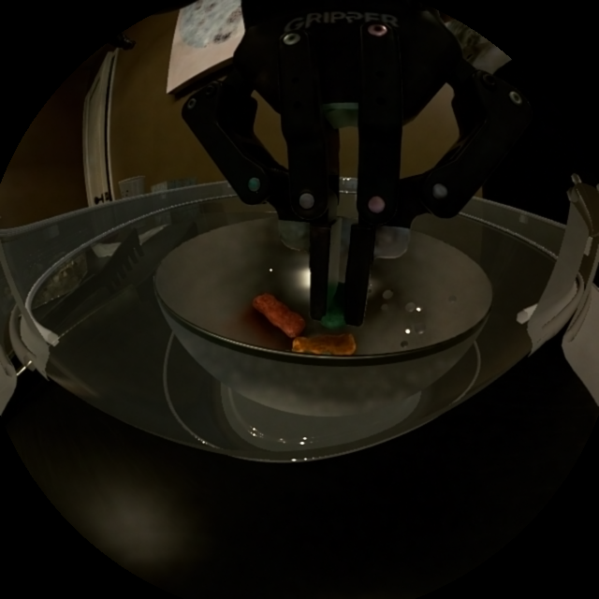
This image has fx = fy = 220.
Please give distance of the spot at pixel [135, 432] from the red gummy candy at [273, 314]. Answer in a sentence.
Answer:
The segment joining the spot at pixel [135, 432] and the red gummy candy at [273, 314] has a length of 92 mm.
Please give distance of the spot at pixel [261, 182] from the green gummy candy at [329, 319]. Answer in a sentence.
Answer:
The segment joining the spot at pixel [261, 182] and the green gummy candy at [329, 319] has a length of 53 mm.
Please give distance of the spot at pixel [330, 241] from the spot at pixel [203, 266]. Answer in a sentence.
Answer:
The segment joining the spot at pixel [330, 241] and the spot at pixel [203, 266] has a length of 65 mm.
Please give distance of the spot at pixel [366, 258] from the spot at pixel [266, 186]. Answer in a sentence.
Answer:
The segment joining the spot at pixel [366, 258] and the spot at pixel [266, 186] has a length of 39 mm.
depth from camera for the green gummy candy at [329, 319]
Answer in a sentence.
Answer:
The green gummy candy at [329, 319] lies at roughly 80 mm from the camera.
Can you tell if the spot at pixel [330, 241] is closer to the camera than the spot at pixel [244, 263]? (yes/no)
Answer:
Yes
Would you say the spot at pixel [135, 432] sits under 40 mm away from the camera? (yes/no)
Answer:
No
